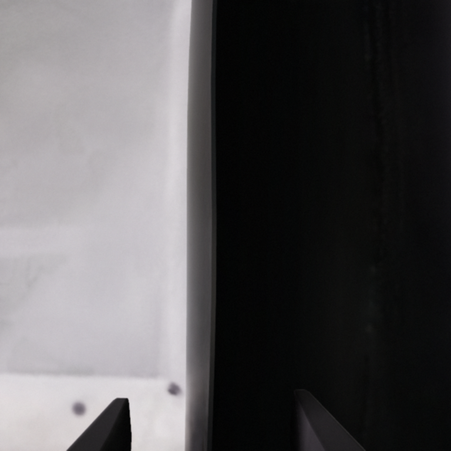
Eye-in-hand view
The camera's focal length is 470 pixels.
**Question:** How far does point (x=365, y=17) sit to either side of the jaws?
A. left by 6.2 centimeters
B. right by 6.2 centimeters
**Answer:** B

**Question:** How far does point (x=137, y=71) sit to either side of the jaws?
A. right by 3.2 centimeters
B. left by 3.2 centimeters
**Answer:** B

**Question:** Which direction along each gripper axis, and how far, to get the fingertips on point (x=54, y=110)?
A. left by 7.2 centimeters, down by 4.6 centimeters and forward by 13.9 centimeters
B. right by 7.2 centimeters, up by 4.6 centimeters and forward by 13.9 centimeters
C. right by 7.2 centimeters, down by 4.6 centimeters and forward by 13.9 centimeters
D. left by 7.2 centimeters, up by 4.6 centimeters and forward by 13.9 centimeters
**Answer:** D

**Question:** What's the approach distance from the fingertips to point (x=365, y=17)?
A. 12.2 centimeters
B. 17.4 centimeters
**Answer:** A

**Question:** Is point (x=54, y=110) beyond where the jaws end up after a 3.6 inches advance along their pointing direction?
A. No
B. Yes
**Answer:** B

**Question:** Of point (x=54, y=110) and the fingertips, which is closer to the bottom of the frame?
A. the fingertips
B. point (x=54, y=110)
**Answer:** A

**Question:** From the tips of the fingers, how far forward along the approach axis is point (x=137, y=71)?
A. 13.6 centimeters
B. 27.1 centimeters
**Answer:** A

